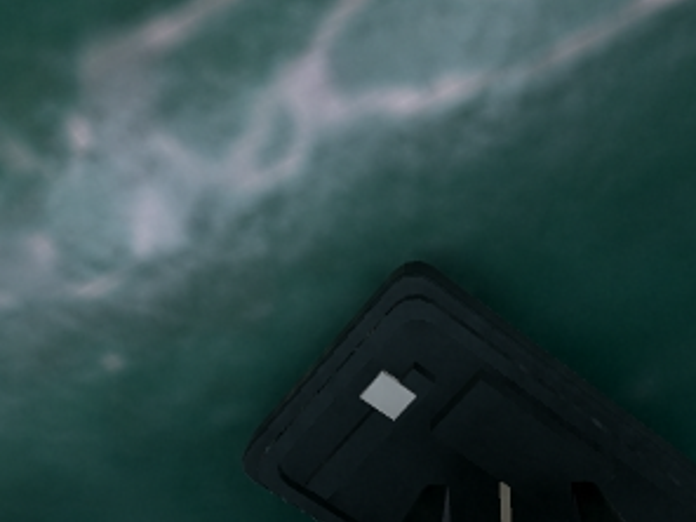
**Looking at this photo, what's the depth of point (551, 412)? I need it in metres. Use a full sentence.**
The distance between the lens and point (551, 412) is 0.104 m.

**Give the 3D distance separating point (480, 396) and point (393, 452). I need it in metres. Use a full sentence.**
Going straight from point (480, 396) to point (393, 452) covers 0.016 m.

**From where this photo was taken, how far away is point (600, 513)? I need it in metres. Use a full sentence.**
Point (600, 513) sits 0.089 m from the camera.

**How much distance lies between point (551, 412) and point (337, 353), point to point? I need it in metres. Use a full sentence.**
The distance from point (551, 412) to point (337, 353) is 0.029 m.

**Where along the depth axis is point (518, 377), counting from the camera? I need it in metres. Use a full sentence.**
The depth of point (518, 377) is 0.101 m.

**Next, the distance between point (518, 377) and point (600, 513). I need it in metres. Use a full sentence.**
distance from point (518, 377) to point (600, 513) is roughly 0.020 m

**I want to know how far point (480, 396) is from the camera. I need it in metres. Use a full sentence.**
Seen from the camera, point (480, 396) lies at a depth of 0.101 m.

